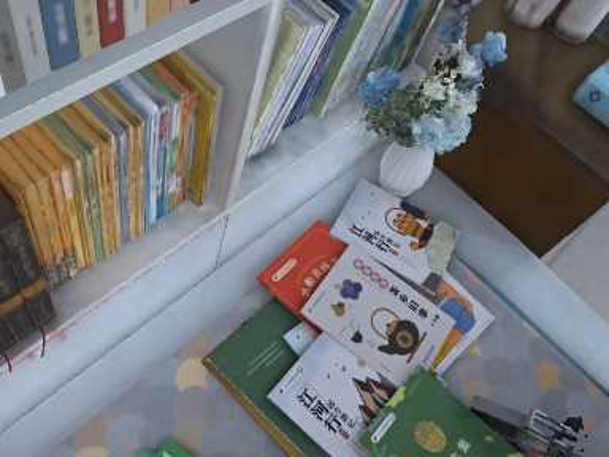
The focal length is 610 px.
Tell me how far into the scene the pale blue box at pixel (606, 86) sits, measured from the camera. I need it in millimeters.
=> approx. 1031 millimetres
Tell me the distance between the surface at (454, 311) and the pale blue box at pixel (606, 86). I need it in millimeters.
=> approx. 448 millimetres
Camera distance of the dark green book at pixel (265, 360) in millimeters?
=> approx. 954 millimetres
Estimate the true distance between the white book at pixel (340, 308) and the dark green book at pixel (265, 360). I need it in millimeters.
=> approx. 148 millimetres
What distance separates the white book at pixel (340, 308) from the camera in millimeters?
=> approx. 1000 millimetres
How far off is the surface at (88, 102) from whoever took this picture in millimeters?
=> approx. 637 millimetres
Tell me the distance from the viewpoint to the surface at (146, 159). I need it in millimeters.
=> approx. 695 millimetres
